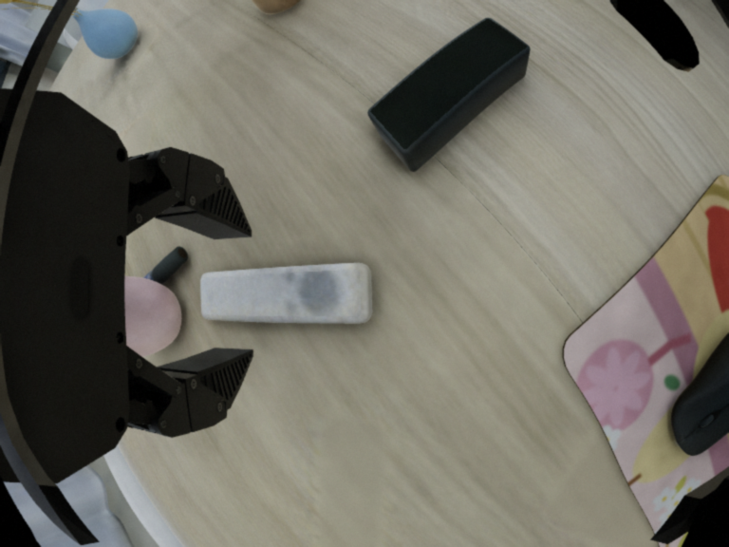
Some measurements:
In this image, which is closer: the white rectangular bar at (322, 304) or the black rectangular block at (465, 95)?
the black rectangular block
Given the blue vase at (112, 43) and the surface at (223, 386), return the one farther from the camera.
the blue vase at (112, 43)
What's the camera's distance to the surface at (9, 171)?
0.009 metres
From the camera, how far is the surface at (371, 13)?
0.233 metres
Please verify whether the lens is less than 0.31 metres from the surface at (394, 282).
yep
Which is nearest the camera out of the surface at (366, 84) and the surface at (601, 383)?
the surface at (601, 383)
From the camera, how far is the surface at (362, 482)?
0.214 metres
